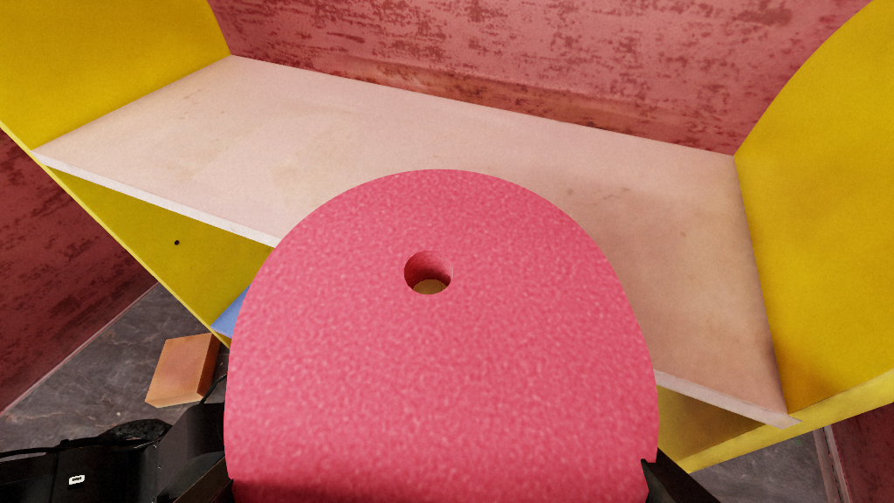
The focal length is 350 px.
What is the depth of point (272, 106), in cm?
31.0
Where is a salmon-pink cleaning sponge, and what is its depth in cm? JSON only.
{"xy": [182, 365], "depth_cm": 54.7}
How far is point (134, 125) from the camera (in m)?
0.288
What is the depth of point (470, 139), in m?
0.278
